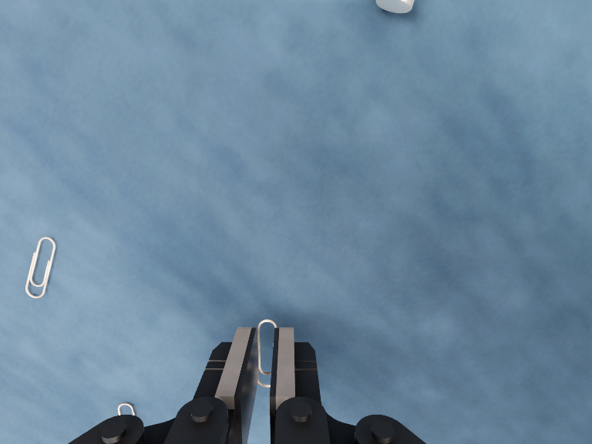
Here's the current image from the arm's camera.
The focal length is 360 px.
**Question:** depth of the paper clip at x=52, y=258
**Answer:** about 143 mm

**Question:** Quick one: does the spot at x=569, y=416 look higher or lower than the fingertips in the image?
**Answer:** lower

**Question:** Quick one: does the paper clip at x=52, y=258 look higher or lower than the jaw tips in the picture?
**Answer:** higher

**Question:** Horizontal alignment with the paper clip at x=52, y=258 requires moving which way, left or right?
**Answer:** left

